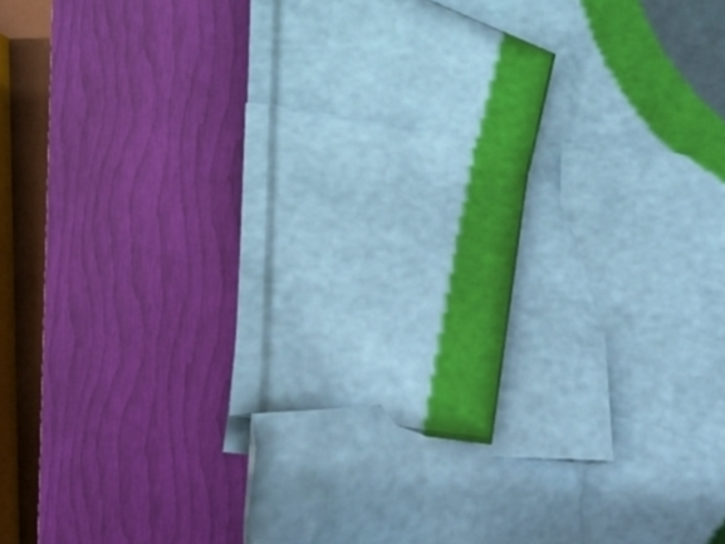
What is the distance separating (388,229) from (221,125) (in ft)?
0.203

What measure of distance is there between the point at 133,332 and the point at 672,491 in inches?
5.60

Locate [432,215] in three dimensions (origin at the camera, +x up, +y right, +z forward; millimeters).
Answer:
(13, 16, 191)

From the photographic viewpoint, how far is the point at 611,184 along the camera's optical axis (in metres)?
0.201

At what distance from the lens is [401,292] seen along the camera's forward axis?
184mm

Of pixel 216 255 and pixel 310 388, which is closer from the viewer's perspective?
pixel 310 388

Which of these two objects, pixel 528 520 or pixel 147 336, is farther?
pixel 147 336

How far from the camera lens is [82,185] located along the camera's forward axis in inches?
8.85

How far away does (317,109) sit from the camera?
0.196 meters

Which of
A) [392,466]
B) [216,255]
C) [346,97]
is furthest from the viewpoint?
[216,255]

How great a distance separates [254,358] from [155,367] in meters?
0.059

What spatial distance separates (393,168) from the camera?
0.633ft

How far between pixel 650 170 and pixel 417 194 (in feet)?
0.191

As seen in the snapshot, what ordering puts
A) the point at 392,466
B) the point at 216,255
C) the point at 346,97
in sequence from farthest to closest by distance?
the point at 216,255 → the point at 346,97 → the point at 392,466

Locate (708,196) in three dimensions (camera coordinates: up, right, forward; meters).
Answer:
(0.018, 0.084, 0.199)

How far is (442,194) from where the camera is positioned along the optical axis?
0.193m

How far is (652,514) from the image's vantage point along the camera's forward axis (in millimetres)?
195

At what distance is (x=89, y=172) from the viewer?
0.737ft

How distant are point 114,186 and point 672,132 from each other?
14.6 cm

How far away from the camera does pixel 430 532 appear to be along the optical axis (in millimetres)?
178

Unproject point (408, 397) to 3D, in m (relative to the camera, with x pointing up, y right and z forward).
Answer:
(-0.027, 0.010, 0.177)

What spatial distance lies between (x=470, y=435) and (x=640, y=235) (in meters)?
0.066

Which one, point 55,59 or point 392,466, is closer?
point 392,466
